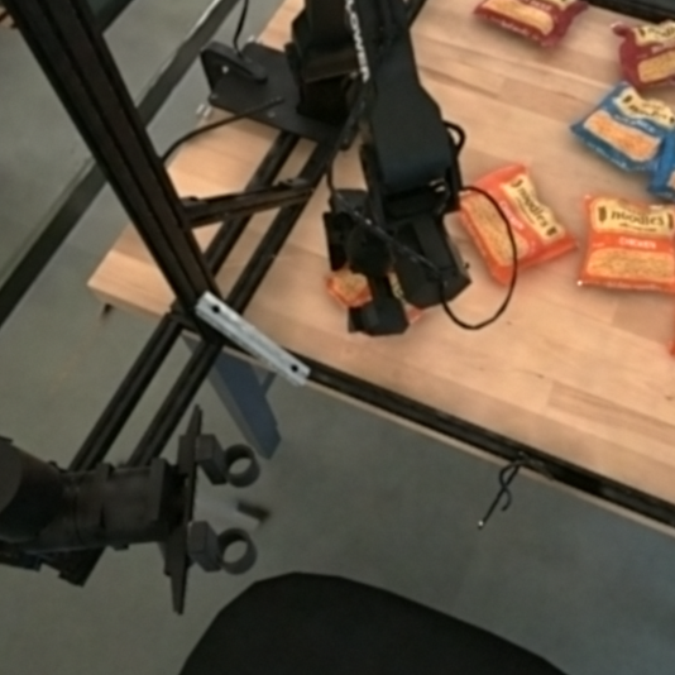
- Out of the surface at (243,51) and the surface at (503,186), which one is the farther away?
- The surface at (243,51).
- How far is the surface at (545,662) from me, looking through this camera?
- Roughly 82.9 cm.
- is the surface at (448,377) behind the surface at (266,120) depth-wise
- No.
